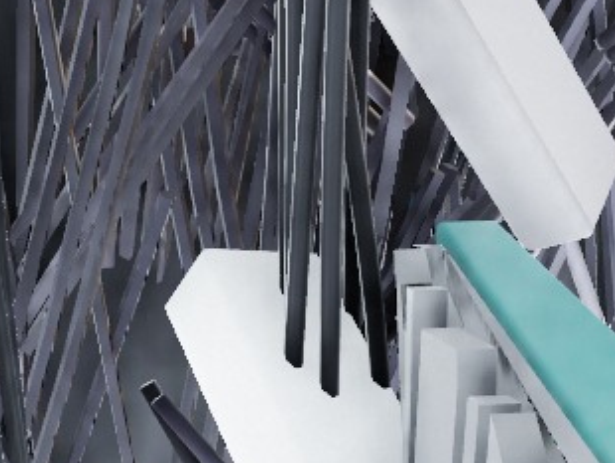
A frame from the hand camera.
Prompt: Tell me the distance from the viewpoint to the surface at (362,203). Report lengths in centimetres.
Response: Somewhere near 7.5 cm.

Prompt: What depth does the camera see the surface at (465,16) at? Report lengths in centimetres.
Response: I'd say 7.9 cm.

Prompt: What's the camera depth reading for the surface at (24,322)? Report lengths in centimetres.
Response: About 9.3 cm.

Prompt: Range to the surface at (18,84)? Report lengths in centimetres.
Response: 9.2 cm or so.

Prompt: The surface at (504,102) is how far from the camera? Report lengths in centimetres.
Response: Looks like 8.2 cm.

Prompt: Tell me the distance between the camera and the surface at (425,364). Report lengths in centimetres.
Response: 6.4 cm from the camera.

